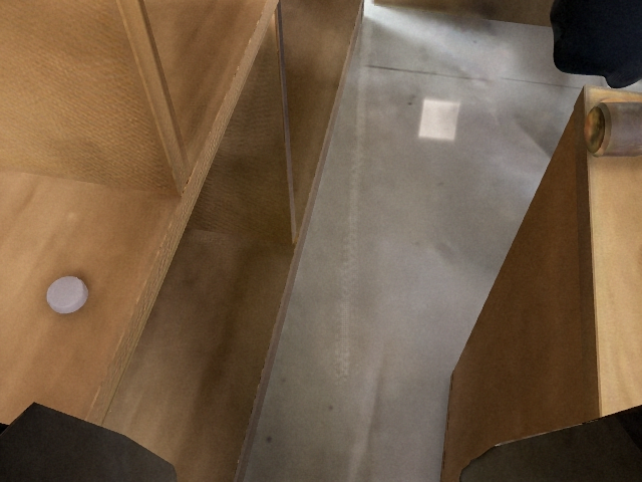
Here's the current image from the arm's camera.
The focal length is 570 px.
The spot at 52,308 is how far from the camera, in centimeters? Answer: 26.2
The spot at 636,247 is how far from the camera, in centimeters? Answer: 25.6
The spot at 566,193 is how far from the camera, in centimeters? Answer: 31.7
